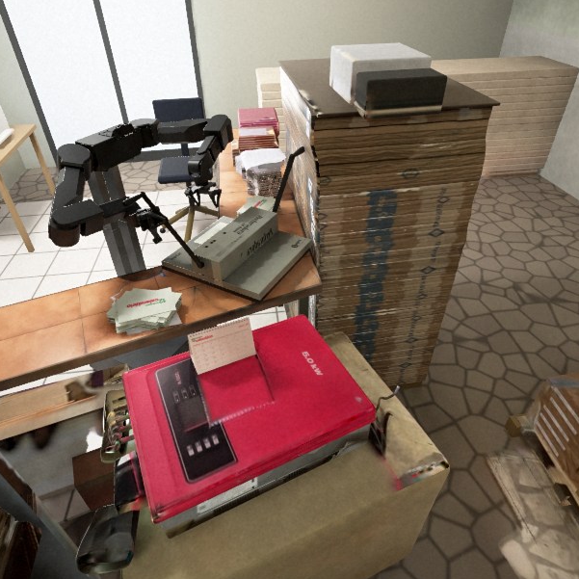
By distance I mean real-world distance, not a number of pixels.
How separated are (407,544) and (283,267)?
3.705 ft

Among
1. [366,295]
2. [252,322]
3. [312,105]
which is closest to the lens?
[312,105]

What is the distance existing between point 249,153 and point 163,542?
6.040ft

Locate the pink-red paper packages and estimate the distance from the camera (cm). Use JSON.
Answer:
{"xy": [268, 118], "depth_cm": 270.8}

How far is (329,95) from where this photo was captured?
158.0 centimetres

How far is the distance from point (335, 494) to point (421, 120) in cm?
126.0

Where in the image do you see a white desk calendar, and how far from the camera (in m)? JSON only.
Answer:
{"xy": [204, 346], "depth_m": 1.288}

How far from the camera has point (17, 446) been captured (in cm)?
172.7

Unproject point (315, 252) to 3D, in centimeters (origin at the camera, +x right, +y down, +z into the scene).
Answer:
(11.3, -15.8, 183.0)

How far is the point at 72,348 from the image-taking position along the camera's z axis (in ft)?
4.708

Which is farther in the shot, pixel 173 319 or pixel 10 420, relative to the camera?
pixel 10 420

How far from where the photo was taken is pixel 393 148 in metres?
1.539

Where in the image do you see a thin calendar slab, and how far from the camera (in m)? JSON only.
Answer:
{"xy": [158, 302], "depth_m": 1.543}

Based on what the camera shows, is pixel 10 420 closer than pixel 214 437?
No

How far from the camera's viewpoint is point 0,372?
1355 mm

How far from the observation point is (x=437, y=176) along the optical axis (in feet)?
5.365

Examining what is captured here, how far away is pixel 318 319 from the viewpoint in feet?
6.534

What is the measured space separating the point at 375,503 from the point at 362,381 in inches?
16.57

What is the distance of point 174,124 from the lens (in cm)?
194.4

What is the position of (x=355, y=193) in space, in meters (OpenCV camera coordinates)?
(0.251, -0.368, 1.619)
